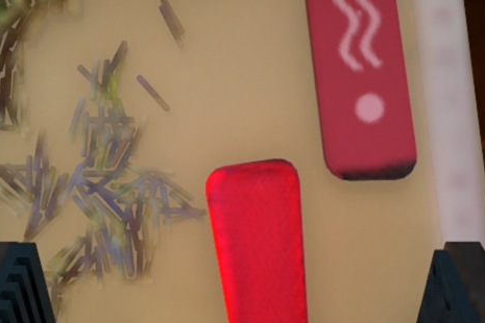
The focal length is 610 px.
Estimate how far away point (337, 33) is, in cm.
13.8
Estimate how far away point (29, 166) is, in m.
0.147
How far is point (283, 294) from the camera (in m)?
0.140
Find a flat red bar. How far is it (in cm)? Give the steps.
Position in the image: (368, 75)
Edge pixels: (316, 94), (407, 83)
Size in the image = √((407 − 316)² + (94 − 83)²) = 92 px
Physical size ≈ 2.1 cm
Depth = focal length × physical size / size in the image = 610 × 2.1 / 92 = 13.9 cm
